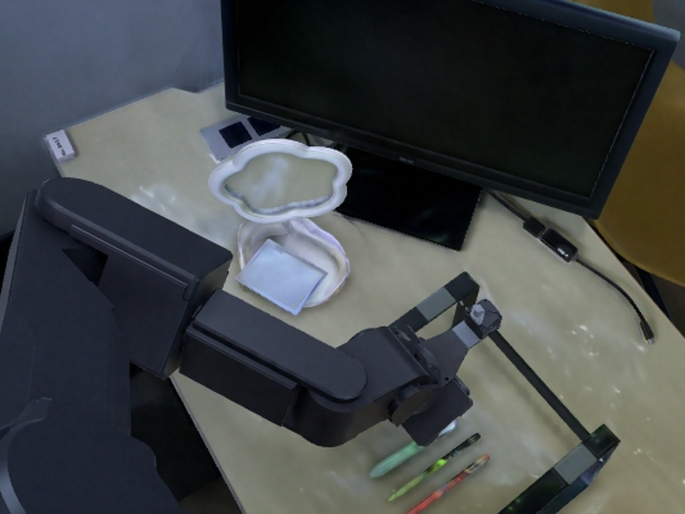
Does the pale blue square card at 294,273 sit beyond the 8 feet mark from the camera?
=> no
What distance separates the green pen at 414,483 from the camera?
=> ~3.7 feet
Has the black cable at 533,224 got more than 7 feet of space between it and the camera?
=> no
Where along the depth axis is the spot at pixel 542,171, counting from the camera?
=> ~4.0 feet
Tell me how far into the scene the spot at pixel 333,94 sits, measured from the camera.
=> ~4.1 feet
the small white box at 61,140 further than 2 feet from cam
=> yes
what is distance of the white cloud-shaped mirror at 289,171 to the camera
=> ~3.6 feet
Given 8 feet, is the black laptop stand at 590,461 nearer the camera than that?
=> yes
